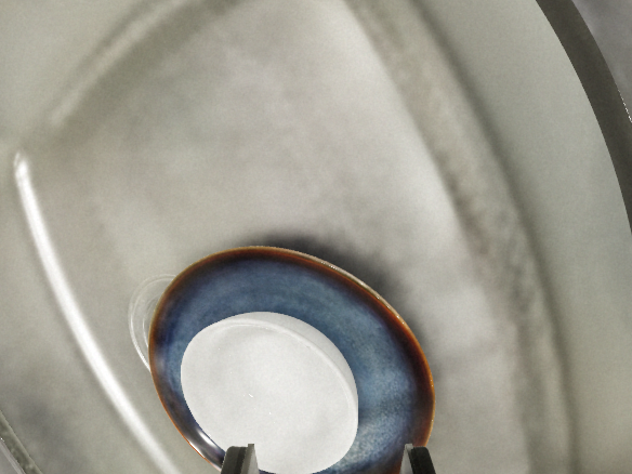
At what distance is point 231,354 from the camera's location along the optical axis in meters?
0.241

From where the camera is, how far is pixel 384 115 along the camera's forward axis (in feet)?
0.655

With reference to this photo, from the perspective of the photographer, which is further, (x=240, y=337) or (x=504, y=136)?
(x=240, y=337)

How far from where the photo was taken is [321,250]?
0.226 m

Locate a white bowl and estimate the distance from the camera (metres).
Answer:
(245,402), 0.242 metres

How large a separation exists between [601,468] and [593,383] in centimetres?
6.4

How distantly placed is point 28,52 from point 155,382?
29.1cm

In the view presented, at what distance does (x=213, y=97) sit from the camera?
0.227m

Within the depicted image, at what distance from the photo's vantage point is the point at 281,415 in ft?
0.789

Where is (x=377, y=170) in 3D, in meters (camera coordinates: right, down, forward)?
(0.037, -0.040, 0.207)

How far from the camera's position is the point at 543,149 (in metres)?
0.108

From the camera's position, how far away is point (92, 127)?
257mm

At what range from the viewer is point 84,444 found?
24.0 cm

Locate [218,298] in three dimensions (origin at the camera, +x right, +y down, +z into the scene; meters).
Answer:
(-0.071, 0.043, 0.243)

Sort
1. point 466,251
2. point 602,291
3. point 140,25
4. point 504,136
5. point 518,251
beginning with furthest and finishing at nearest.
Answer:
point 140,25 > point 466,251 > point 518,251 > point 504,136 > point 602,291

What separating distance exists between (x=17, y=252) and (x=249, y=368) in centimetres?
26.3

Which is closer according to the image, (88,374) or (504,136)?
(504,136)

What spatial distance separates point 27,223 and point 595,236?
0.437 metres
